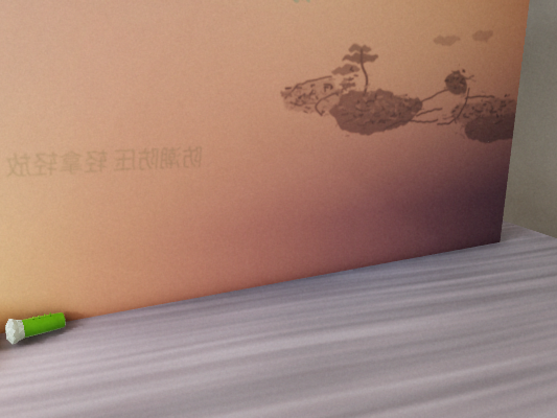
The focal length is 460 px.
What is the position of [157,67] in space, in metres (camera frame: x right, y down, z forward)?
(-0.129, -0.151, 0.487)

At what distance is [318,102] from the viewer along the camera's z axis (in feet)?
1.841

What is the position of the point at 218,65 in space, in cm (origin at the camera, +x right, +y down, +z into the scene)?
(-6.6, -16.0, 50.9)

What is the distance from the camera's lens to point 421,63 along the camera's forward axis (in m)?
0.598

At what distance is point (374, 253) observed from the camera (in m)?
0.647

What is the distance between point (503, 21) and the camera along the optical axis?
627 millimetres

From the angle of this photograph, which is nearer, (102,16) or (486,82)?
(102,16)

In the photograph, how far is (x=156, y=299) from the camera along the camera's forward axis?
0.550m

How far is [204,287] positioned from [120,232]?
0.123 m

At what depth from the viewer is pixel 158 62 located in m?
0.486

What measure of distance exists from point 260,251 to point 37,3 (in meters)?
0.356

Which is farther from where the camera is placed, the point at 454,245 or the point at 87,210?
the point at 454,245

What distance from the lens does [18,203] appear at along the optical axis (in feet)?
1.549

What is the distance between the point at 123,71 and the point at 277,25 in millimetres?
178

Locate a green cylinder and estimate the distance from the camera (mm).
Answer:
[32,323], 482 mm

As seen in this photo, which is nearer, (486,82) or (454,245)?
(486,82)

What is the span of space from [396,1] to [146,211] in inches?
15.55

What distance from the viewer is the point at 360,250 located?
2.089 feet
